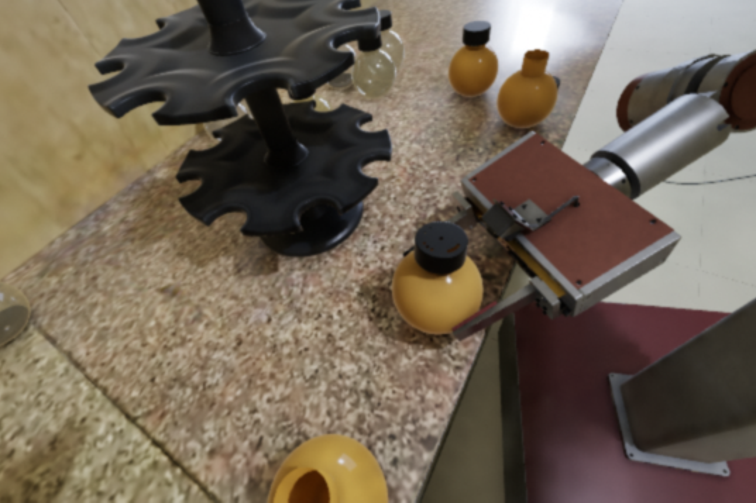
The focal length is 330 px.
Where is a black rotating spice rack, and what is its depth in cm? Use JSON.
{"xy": [246, 37], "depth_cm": 26.7}
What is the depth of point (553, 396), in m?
0.78
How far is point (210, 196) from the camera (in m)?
0.33
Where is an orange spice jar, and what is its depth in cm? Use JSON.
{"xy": [467, 66], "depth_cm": 52.5}
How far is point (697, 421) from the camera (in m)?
0.53
